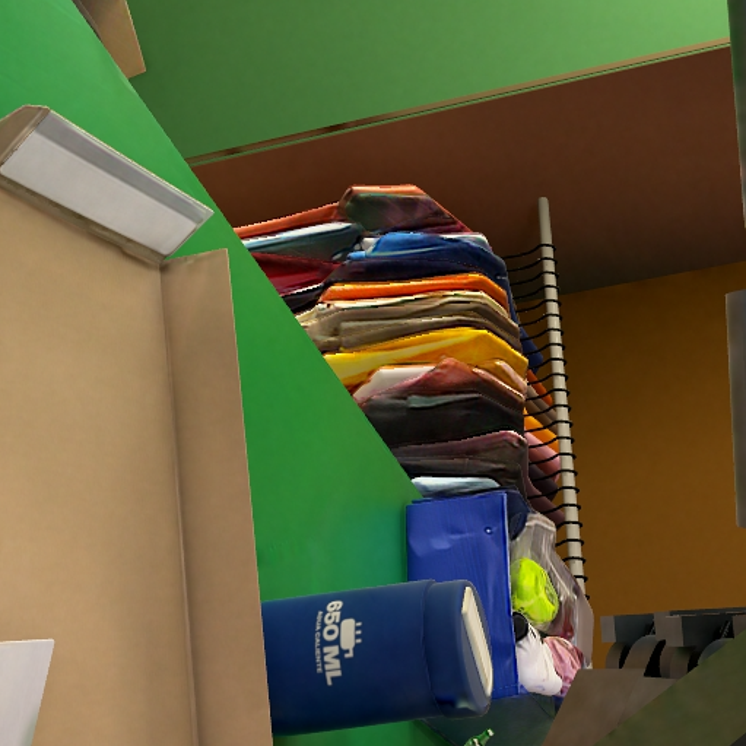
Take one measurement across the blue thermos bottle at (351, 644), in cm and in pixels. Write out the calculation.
Physical size ≈ 8.3 cm
Endpoints: (345, 589), (362, 726)
Size in pixels = √((362 - 345)² + (726 - 589)²) = 138 px
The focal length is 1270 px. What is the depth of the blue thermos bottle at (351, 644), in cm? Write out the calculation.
Distance from the camera = focal length × physical size / size in pixels = 1270 × 8.3 / 138 = 76.4 cm
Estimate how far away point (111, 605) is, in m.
0.637
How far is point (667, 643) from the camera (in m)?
0.259
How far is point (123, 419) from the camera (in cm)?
68.1
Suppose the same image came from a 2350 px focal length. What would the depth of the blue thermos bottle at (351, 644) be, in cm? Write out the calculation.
Distance from the camera = focal length × physical size / size in pixels = 2350 × 8.3 / 138 = 141.3 cm
